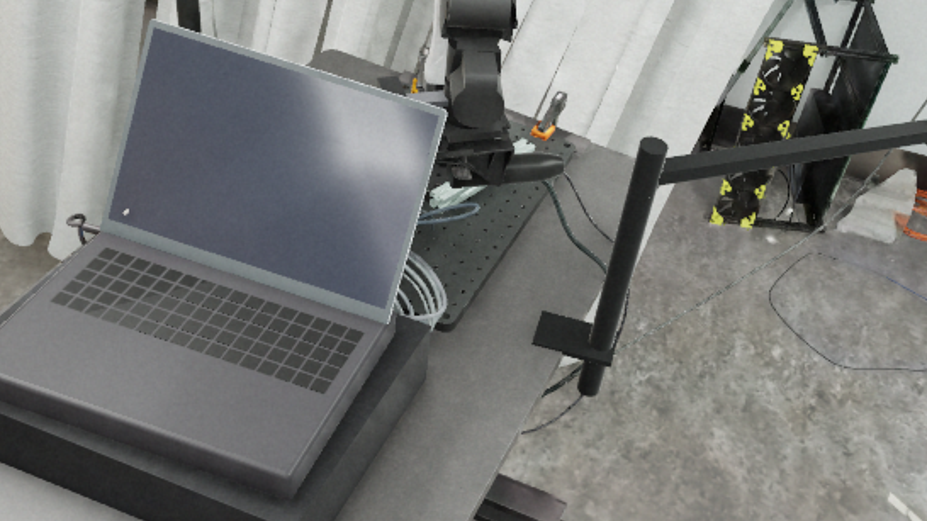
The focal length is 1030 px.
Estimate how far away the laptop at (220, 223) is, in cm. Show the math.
Real span ≈ 42.5 cm
Opposite edges: (142, 450), (278, 57)
Span in pixels = √((278 - 142)² + (450 - 57)²) = 416 px
Distance from the camera = focal length × real span / span in pixels = 1030 × 42.5 / 416 = 105.2 cm
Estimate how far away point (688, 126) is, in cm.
204.8
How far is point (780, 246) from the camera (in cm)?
309.1
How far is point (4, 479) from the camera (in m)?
1.042
